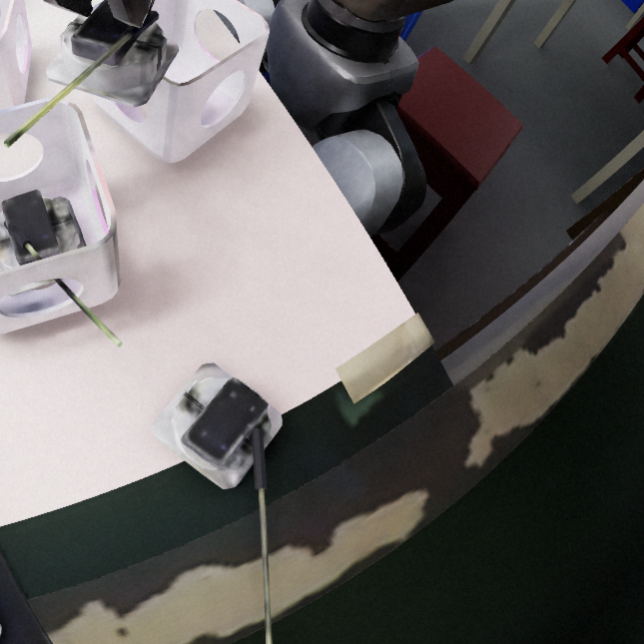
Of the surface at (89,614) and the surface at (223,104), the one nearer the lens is the surface at (89,614).
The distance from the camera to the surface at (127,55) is 16.0 centimetres.
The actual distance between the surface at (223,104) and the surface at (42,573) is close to 29.7 centimetres.
